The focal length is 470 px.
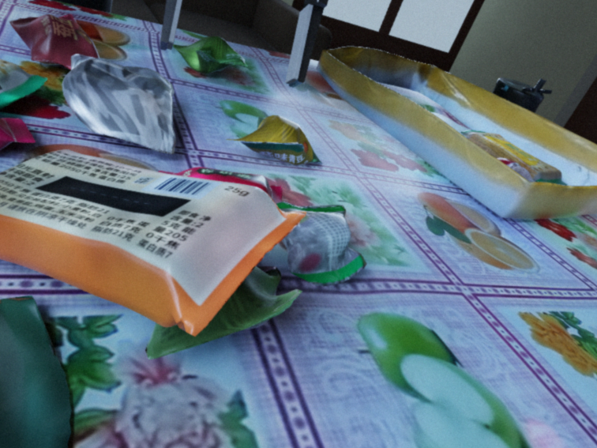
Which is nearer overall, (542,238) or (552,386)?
(552,386)

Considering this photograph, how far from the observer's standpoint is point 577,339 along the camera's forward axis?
25.5 centimetres

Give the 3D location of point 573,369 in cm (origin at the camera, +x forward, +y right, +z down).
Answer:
(22.8, 12.8, 6.8)

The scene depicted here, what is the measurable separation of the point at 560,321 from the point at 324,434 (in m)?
0.179

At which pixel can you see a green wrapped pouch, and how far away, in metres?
(219, 54), 0.413 metres

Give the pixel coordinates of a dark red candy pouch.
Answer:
(44, 37)

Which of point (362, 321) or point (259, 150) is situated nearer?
point (362, 321)

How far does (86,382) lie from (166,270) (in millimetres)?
48

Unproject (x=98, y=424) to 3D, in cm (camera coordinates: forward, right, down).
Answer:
(12.7, -5.5, 5.5)

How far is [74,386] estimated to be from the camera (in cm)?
13.4

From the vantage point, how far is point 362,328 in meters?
0.197

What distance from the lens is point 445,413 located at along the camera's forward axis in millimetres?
173

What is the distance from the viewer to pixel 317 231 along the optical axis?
22.0 centimetres

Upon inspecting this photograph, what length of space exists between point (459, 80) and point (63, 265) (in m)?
0.582

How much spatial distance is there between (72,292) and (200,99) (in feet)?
0.798

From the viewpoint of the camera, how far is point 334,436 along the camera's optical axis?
150 millimetres

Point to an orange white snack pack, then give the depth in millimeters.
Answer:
(125, 254), 124 millimeters

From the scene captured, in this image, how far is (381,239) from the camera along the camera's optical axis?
0.271m

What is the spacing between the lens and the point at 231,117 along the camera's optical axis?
0.358 metres

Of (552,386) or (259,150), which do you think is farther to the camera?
(259,150)

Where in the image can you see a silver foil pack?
(132, 107)

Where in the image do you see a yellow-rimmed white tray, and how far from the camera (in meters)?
[476,175], 0.381 meters
